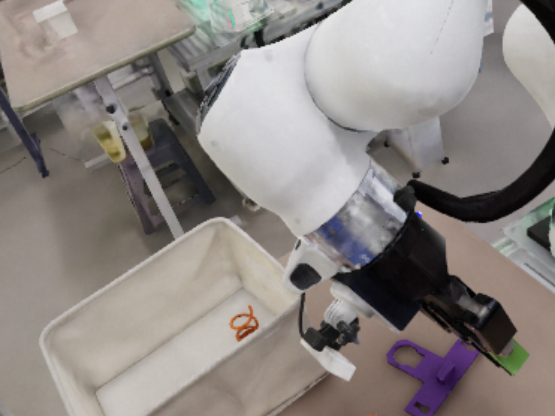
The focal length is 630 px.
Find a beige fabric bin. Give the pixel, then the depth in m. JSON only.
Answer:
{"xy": [132, 398], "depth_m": 0.829}

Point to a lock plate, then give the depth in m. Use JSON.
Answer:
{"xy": [461, 358], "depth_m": 0.750}

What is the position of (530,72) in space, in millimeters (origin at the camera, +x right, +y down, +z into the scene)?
(326, -174, 820)

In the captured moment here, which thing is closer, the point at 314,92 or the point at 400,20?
the point at 400,20

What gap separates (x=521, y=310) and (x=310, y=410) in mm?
288

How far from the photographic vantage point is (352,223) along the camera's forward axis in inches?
18.69

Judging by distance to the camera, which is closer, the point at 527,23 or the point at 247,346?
the point at 247,346

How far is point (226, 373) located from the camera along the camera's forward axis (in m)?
0.675

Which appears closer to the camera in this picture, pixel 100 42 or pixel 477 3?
pixel 477 3

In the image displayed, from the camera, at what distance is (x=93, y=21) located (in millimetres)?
2126

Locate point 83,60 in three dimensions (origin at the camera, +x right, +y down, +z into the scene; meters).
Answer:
(-0.582, -0.441, 1.877)

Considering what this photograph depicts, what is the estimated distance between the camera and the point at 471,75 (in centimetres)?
40.2

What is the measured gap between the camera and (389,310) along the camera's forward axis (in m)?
0.506

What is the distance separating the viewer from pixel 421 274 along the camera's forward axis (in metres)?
0.499

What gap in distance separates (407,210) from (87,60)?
159.4 cm

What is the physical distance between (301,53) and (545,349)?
0.479 meters

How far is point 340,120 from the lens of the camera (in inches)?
18.68

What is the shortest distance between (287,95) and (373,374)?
1.421 ft

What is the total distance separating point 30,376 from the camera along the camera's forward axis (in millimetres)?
2166
